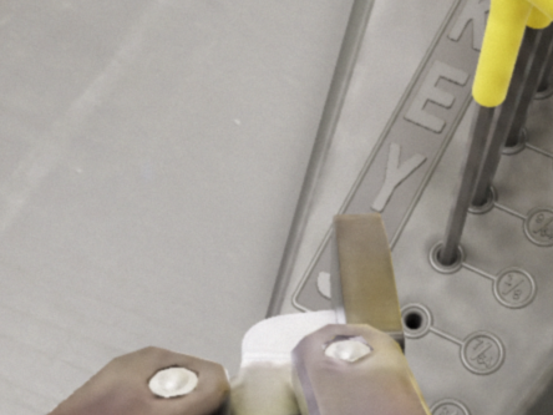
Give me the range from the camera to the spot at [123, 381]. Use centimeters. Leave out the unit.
11.7
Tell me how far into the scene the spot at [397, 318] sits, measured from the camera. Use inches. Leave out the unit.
5.3
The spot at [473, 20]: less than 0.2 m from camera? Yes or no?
No.
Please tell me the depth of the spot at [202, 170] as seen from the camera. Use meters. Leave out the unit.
0.292
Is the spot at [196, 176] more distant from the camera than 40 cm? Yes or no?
No.
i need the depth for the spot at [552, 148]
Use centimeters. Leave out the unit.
26.3
